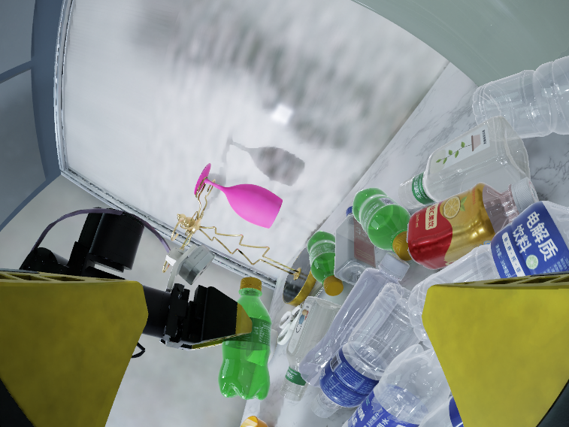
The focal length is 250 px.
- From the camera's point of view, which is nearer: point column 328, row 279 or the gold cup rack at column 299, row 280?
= point column 328, row 279
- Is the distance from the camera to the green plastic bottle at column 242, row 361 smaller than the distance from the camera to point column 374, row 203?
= Yep.
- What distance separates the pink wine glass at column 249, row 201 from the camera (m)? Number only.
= 0.48
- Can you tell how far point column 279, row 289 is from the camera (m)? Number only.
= 0.76
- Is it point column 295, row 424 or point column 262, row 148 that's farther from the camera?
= point column 262, row 148
